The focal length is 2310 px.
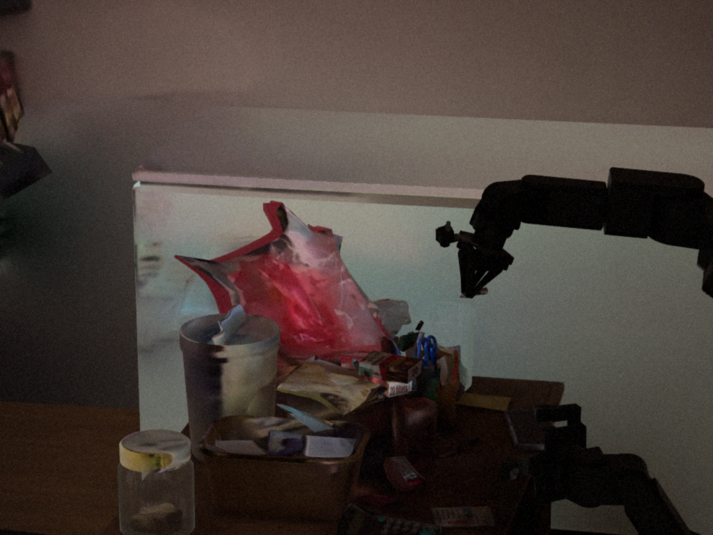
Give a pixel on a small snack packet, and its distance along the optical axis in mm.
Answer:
(395, 469), 3715 mm

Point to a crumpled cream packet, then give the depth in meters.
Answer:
[323, 379], 3.782 meters

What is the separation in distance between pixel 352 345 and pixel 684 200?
2.076ft

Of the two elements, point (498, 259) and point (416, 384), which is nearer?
point (416, 384)

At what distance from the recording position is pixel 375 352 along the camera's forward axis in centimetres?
382.3

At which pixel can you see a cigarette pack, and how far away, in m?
[400,366], 3.764 m

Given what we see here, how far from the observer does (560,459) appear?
11.038 feet

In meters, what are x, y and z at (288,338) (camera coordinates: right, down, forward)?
(-0.116, 0.121, 3.956)

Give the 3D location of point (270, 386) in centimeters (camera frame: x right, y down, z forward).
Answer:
(-14.3, 19.8, 382.7)

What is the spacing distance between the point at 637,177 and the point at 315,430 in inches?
31.02

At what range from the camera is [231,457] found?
3.592 m

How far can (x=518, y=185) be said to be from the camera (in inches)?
159.91

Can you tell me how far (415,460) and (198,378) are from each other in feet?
1.257

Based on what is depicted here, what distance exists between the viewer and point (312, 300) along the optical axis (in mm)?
3975

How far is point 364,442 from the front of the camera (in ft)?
11.948

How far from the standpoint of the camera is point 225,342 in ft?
12.481

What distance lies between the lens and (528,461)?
11.081 ft

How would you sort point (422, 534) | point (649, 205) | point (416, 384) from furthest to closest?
point (649, 205) → point (416, 384) → point (422, 534)

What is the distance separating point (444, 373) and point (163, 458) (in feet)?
2.388

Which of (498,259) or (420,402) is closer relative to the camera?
(420,402)
